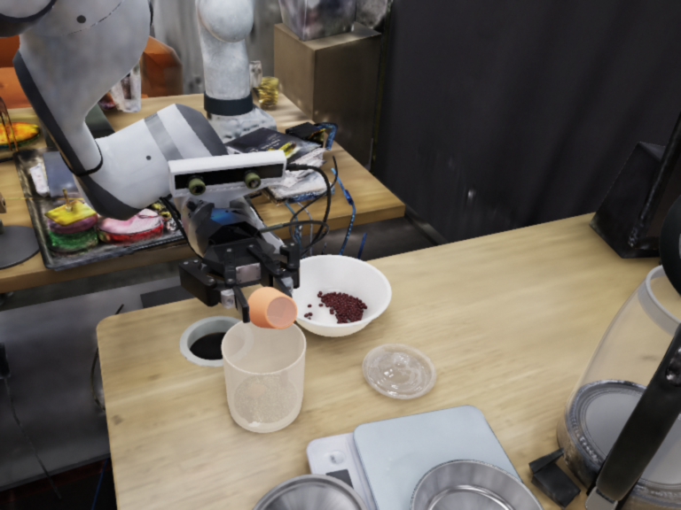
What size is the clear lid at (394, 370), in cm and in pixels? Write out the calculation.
Real span ~ 9.0 cm
Edges: (362, 370), (436, 370)
Span in the image = 436 - 362 = 74 px
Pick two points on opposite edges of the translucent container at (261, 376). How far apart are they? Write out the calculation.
Real span ~ 8.4 cm
Edges: (224, 374), (304, 379)
Span in the image = sqrt((304 - 224)**2 + (379 - 374)**2) = 80 px
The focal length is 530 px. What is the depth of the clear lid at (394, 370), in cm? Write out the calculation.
Depth = focal length * real span / span in the image = 530 * 9.0 / 74 = 64.5 cm
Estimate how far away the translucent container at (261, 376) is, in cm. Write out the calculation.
Depth = focal length * real span / span in the image = 530 * 8.4 / 80 = 55.6 cm
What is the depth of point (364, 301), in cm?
76.6
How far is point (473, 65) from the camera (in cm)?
191.0
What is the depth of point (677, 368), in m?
0.39
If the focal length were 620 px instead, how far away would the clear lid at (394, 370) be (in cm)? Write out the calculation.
Depth = focal length * real span / span in the image = 620 * 9.0 / 74 = 75.4 cm
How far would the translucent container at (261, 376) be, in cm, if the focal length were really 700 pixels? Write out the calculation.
Depth = focal length * real span / span in the image = 700 * 8.4 / 80 = 73.5 cm
